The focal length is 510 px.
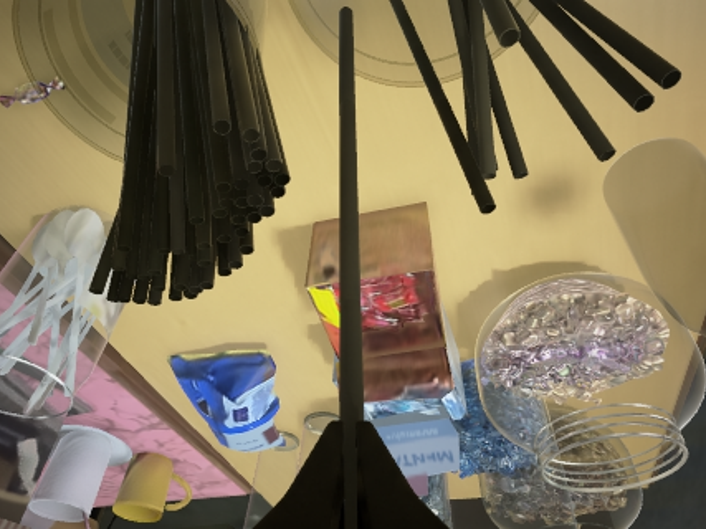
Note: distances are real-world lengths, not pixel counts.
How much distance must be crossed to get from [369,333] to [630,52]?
351mm

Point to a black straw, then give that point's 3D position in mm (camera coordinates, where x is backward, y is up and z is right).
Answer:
(420, 58), at (-230, 93, 31)

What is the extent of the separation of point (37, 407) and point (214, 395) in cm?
19.6

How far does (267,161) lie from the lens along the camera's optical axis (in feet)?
0.56

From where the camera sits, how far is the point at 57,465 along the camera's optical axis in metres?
0.69

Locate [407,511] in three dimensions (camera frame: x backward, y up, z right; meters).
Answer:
(-0.070, -0.034, 0.007)

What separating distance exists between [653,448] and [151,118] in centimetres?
45.8

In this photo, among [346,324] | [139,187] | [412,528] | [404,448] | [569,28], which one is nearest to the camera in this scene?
[412,528]

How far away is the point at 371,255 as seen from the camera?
1.287ft

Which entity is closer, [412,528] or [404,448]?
[412,528]

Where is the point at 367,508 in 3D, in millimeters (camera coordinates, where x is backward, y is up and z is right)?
(-71, -34, 2)

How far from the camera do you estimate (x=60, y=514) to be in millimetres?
701

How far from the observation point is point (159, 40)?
21.6 centimetres

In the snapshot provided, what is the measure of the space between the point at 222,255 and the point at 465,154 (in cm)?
10.6

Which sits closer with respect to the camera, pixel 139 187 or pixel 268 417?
pixel 139 187

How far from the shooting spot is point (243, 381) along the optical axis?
0.55 meters

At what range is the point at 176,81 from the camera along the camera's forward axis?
0.25 m

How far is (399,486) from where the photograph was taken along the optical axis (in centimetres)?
7.7
